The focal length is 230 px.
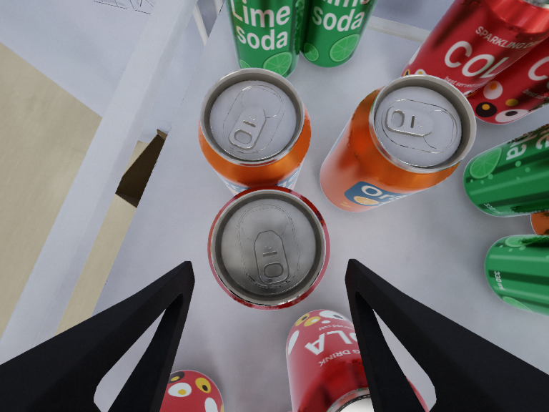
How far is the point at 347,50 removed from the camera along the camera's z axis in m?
0.226

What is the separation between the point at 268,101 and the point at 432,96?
0.292 ft

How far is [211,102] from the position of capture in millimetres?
126

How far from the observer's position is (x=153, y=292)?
0.081 m

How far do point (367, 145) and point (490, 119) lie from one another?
20.1 cm

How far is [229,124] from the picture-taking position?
123 millimetres

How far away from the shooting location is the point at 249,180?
0.416ft

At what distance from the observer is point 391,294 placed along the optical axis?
77mm

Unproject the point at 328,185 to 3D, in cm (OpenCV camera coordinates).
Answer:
(4.6, -1.7, 19.8)

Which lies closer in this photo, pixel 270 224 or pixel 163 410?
pixel 270 224

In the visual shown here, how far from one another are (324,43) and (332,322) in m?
0.240

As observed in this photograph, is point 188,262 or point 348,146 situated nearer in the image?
point 188,262

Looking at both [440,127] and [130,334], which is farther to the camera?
[440,127]

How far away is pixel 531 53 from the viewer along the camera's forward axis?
6.98 inches

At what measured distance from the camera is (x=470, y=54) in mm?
170

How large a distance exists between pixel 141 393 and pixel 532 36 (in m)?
0.281

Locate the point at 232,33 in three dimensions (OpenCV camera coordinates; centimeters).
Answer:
(-3.6, -15.1, 20.3)
